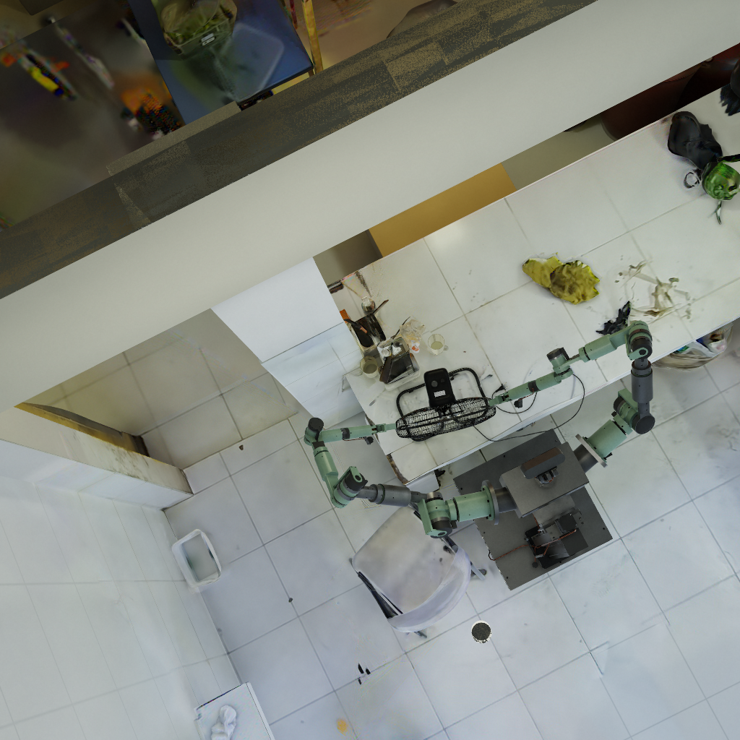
The white plastic container at (199, 547) farther than the yellow green rag at (560, 277) by?

The white plastic container at (199, 547) sits 2.7 feet further back.

In terms of distance to the camera, which is greater: the white chair at (391, 557) or the black fan at (444, 400)?

I think the white chair.

what is the distance from camera to the spot at pixel (502, 368) minus the distance to the spot at pixel (263, 264)

5.0 feet.

How distant is the white plastic container at (199, 547) from the black sheet at (694, 142)?

My estimate is 10.1 feet.

I'm trying to tell which is farther from the camera, the black sheet at (694, 142) or the spot at pixel (129, 324).

The more distant is the black sheet at (694, 142).

Give me the direct distance from the yellow green rag at (560, 277) to the white chair at (391, 557).

Around 4.9 feet.

Depth of the spot at pixel (11, 384) from the viewer?

I'd say 8.8 feet.

